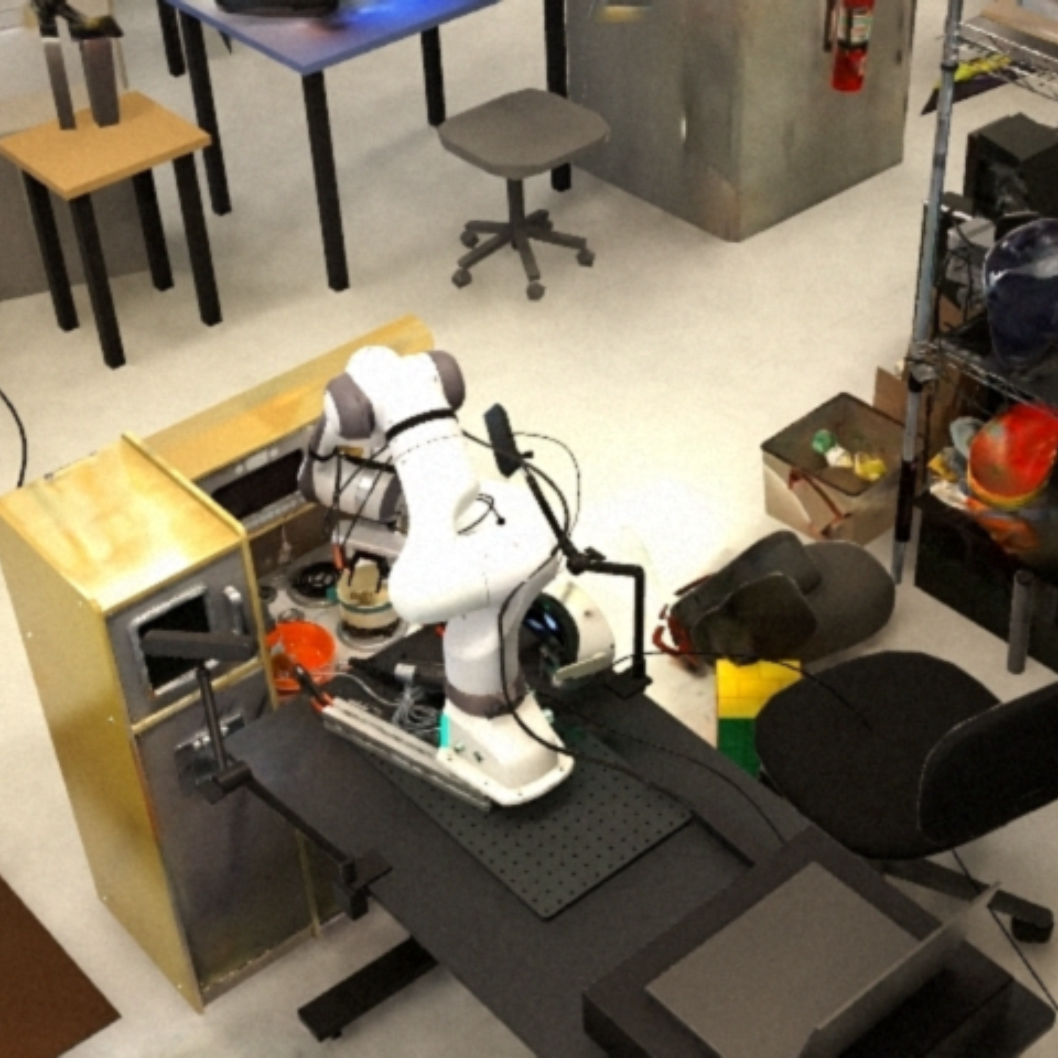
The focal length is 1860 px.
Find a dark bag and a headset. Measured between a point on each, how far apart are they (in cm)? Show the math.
Dark bag: pixel (781, 616), depth ≈ 383.3 cm
Headset: pixel (585, 651), depth ≈ 296.1 cm
Gap across the image ≈ 44.8 cm
Depth gap = 383.3 - 296.1 = 87.2 cm
Straight-line distance = √(gap across the image² + depth gap²) = √(44.8² + 87.2²) = 98.0 cm
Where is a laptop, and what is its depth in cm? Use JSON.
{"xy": [818, 933], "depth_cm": 253.3}
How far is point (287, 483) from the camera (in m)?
3.35
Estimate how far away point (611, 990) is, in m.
2.50
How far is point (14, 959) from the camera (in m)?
3.63
